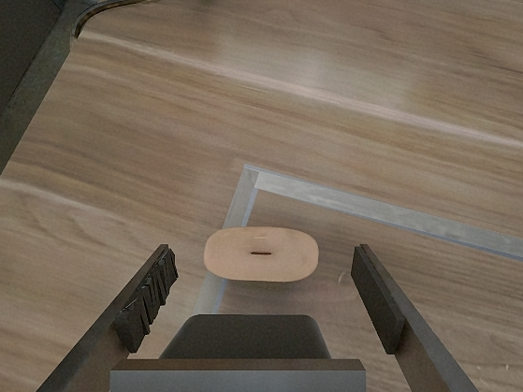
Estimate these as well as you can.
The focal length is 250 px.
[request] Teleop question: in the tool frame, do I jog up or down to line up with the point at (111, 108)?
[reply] Up
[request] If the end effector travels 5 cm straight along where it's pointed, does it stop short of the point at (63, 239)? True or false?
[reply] True
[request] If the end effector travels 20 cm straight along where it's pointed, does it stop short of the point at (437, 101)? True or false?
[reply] False
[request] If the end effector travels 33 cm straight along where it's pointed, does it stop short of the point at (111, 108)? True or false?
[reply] False
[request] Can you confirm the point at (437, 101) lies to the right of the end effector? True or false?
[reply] True
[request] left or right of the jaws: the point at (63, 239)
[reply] left
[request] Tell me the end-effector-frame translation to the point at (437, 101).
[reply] Right: 16.7 cm, then up: 7.8 cm, then forward: 15.0 cm
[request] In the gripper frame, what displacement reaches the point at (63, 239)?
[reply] Left: 17.6 cm, then down: 3.1 cm, then forward: 7.3 cm
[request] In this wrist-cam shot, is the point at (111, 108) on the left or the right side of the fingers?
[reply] left
